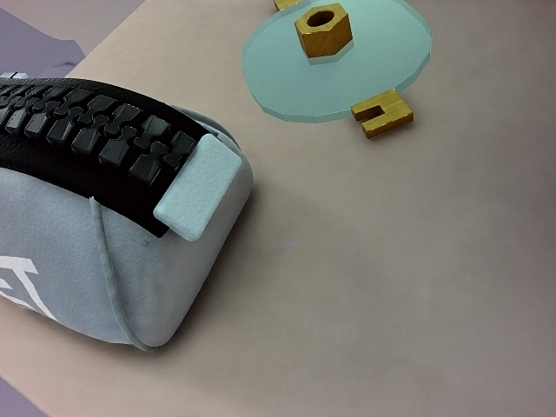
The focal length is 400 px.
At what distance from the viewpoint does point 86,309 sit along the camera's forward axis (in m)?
0.128

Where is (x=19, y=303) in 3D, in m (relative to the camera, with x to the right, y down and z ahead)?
(-0.102, 0.037, 0.158)

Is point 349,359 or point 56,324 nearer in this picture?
point 349,359

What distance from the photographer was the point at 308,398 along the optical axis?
0.388 ft

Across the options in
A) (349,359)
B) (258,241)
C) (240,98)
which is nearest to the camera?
(349,359)

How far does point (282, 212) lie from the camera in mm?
164

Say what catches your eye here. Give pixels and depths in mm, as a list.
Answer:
- grey pencil case (105, 164): 103 mm
- cover (353, 57): 204 mm

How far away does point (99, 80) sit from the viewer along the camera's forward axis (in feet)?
0.977

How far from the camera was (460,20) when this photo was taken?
0.666 ft

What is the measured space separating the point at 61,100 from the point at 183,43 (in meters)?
0.197

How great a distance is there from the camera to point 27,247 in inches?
4.84

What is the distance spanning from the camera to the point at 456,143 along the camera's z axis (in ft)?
0.515

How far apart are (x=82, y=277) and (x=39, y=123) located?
45mm

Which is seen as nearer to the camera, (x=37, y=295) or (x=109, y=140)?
(x=109, y=140)

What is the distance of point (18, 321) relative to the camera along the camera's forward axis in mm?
175

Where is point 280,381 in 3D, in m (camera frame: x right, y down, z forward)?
(0.001, 0.054, 0.124)

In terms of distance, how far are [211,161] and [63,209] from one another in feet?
0.137

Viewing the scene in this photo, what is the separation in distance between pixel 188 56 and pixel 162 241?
0.202 m
